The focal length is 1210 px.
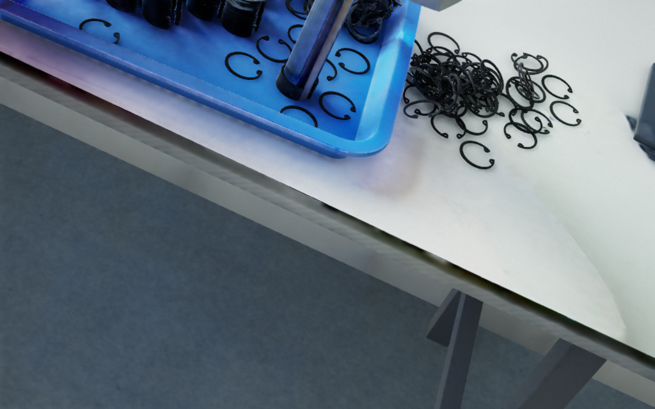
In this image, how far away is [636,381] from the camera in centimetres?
204.8

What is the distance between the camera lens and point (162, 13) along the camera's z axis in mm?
1091

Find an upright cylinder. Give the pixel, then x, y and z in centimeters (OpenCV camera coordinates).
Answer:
(313, 53), at (-1.3, -13.4, 107.0)

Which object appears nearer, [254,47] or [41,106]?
[254,47]

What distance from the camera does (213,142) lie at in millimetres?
1029

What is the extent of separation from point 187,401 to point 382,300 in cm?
42.2

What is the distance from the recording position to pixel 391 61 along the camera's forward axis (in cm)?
115.4

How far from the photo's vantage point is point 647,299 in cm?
109.6

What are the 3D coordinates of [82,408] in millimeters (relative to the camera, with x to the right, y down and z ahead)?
(-337, 281, 1669)

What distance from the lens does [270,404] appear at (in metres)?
1.789

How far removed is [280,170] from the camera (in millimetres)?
1035

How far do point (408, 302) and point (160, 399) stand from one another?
498 mm

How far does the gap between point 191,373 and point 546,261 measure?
82.1 centimetres

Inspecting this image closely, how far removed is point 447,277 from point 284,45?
0.280m

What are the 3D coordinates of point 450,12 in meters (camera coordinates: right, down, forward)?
(0.132, -0.206, 1.302)

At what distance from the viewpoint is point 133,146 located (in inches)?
78.40

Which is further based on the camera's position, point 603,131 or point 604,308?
point 603,131

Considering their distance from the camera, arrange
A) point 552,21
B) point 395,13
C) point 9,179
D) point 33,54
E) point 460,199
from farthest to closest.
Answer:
point 9,179
point 552,21
point 395,13
point 460,199
point 33,54

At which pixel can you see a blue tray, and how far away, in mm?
[187,59], 1085 mm
